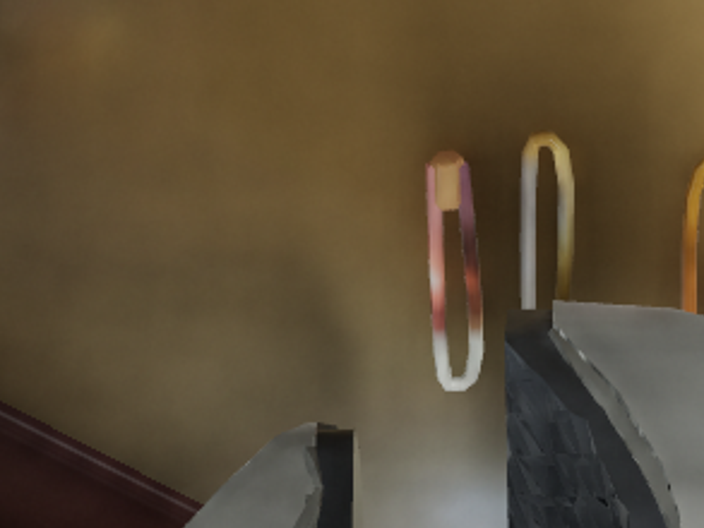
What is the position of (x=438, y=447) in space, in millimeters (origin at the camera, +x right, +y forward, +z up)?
(7, 160, -15)

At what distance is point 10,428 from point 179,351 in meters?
0.02

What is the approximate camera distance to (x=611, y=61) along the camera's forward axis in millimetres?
135

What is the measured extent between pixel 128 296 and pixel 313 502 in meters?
0.04

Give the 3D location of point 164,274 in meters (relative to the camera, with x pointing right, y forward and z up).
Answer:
(-0.014, 0.150, -0.001)

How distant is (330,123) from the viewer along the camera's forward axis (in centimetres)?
14.0

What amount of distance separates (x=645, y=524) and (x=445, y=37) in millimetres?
55

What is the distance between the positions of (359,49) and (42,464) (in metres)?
0.05

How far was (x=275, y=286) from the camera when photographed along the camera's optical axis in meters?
0.15

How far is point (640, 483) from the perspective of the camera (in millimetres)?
89

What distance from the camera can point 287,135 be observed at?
14.1cm

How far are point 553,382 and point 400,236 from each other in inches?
2.05

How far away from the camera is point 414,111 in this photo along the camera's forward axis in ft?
0.46

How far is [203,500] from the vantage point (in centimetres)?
16.6

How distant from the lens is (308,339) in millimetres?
153

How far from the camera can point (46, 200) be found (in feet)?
0.48

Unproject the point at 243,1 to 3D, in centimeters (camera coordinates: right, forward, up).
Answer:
(-0.7, 13.4, 1.8)
